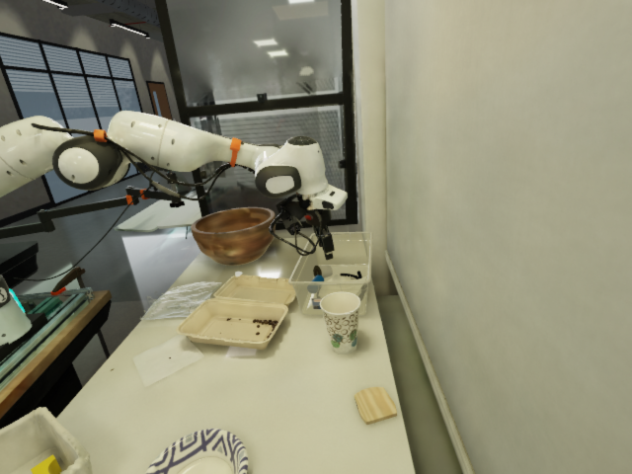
nearest to cam (the white sheet @ <170, 351>|the crumpled clear plastic wrap @ <189, 297>) = The white sheet.
nearest to cam (the large wooden bowl @ <242, 242>|the small tan block @ <380, 408>) = The small tan block.
nearest to cam (the white patterned paper cup @ <338, 324>|the beige takeout clamshell container @ <245, 296>) = The white patterned paper cup.
nearest to cam (the surface at <236, 209>|the surface at <121, 170>) = The surface at <121, 170>.
nearest to cam (the surface at <308, 226>|the surface at <411, 313>) = The surface at <411, 313>.
